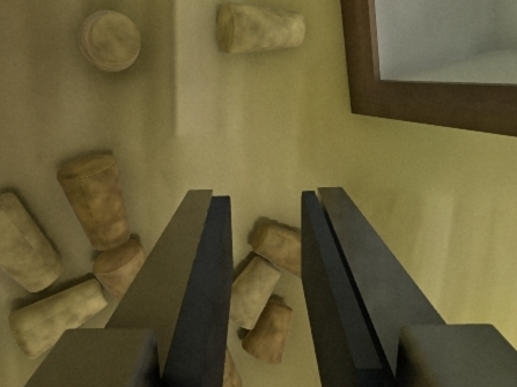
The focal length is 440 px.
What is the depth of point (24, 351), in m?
0.17
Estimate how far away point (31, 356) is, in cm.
17.7
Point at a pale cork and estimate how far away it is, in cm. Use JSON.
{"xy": [54, 315], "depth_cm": 17.9}
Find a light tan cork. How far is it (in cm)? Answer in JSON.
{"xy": [112, 32], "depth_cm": 14.0}
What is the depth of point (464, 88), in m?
0.15
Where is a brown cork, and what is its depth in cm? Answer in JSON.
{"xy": [100, 214], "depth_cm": 17.1}
